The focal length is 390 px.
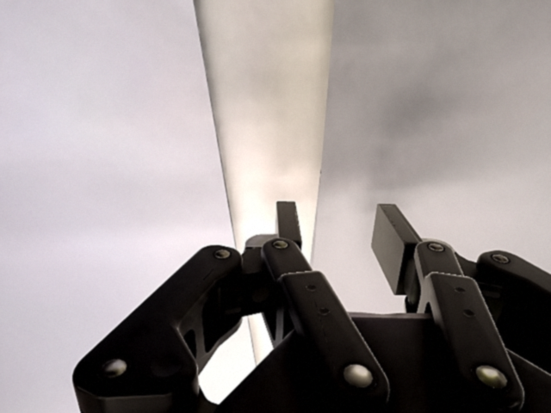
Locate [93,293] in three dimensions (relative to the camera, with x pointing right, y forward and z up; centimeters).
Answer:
(-10.0, 21.3, -4.8)

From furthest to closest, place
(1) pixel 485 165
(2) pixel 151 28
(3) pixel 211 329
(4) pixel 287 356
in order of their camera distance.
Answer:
(1) pixel 485 165 > (2) pixel 151 28 > (3) pixel 211 329 > (4) pixel 287 356

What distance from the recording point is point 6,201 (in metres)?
0.189

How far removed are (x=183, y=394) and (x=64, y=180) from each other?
0.476ft

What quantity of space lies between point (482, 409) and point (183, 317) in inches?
2.62

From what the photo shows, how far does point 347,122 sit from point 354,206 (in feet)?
0.140

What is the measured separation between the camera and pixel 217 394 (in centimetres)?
24.8

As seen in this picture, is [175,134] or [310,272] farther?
[175,134]

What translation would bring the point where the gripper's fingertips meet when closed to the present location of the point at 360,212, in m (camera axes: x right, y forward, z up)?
(0.017, 0.022, 0.004)

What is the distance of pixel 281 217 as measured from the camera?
0.498ft

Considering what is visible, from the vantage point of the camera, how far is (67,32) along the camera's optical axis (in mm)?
159

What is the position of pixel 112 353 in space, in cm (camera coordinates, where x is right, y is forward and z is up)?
(-3.4, 8.2, -3.1)

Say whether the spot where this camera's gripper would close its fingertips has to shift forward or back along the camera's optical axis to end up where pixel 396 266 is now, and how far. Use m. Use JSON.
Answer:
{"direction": "back", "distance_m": 0.031}

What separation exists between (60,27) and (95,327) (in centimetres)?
15.7

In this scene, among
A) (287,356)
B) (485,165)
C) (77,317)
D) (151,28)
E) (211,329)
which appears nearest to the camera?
(287,356)

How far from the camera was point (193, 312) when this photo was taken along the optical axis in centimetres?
10.1

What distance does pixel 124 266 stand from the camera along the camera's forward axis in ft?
0.677

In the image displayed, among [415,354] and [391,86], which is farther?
[391,86]

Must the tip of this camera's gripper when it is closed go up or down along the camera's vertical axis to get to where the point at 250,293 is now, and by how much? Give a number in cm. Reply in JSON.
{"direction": "down", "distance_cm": 2.1}

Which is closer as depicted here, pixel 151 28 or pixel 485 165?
pixel 151 28

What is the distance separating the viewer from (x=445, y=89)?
0.171 m

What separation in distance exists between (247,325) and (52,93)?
0.504ft

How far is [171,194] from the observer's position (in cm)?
19.0

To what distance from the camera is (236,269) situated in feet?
0.383

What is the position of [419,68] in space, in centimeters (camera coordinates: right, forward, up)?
(6.2, 16.7, 5.9)

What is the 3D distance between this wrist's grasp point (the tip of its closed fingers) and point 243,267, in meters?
0.063

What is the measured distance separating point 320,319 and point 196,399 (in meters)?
0.031
